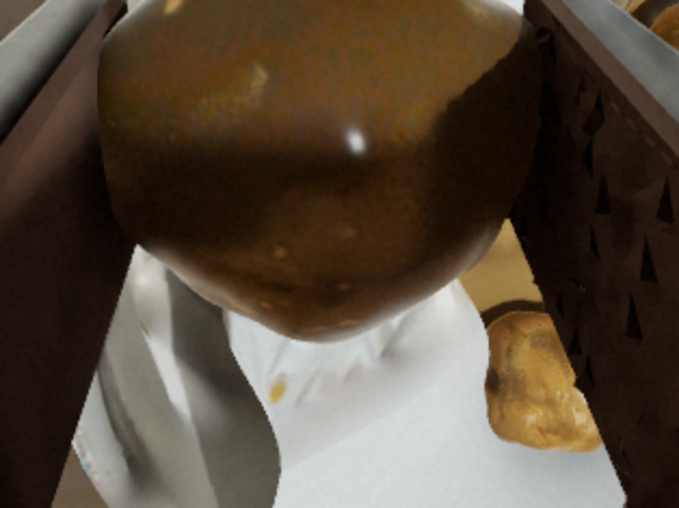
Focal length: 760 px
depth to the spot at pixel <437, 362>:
0.19 metres
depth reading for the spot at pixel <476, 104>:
0.07 metres
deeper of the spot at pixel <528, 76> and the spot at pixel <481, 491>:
the spot at pixel <481, 491>
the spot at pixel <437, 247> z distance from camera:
0.07 metres
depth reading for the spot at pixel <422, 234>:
0.07 metres
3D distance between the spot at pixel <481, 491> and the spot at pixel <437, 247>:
0.19 metres
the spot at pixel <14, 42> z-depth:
0.06 metres
